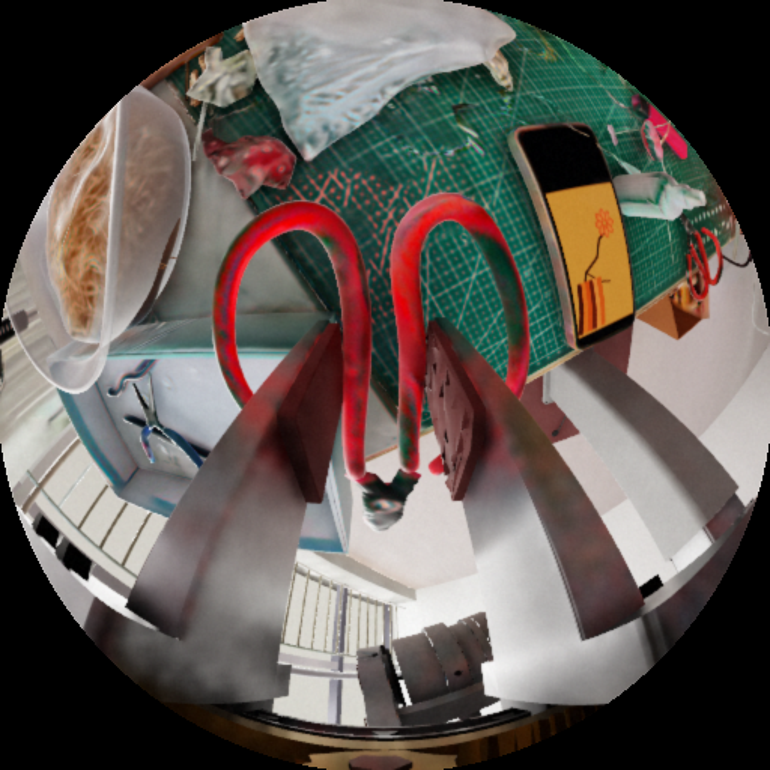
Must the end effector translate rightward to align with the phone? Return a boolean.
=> true
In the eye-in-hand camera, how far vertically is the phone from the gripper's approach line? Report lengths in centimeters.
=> up 4.6cm
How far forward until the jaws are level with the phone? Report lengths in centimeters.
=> 8.2cm
